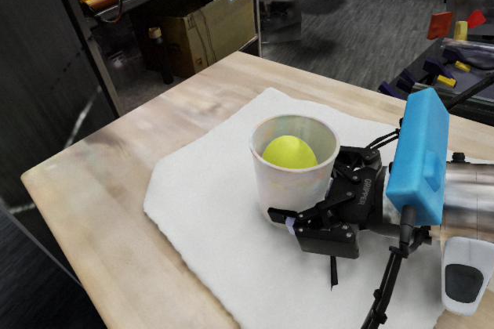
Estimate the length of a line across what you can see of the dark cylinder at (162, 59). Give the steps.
True size ≈ 19.9 cm
Opposite edges: (156, 38), (169, 84)
Size in the image = √((169 − 156)² + (84 − 38)²) = 48 px
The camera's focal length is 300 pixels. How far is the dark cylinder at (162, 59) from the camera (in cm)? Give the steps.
Distance = focal length × true size ÷ size in the image = 300 × 19.9 ÷ 48 = 124.4 cm
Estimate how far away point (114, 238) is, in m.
0.42
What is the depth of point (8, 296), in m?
1.44
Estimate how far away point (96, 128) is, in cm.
91.7
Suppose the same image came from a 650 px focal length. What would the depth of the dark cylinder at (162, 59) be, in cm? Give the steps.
Distance = focal length × true size ÷ size in the image = 650 × 19.9 ÷ 48 = 269.5 cm
